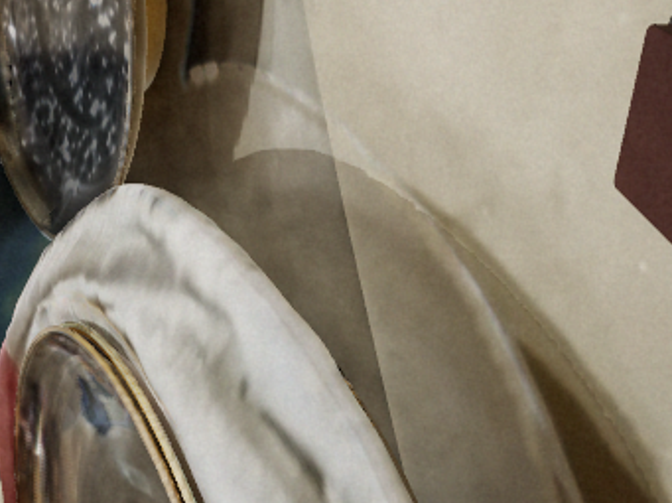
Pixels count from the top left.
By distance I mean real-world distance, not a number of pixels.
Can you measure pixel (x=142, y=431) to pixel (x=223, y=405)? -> ~4.2 centimetres
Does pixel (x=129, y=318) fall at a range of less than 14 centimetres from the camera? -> No
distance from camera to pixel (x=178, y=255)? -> ~33.1 centimetres
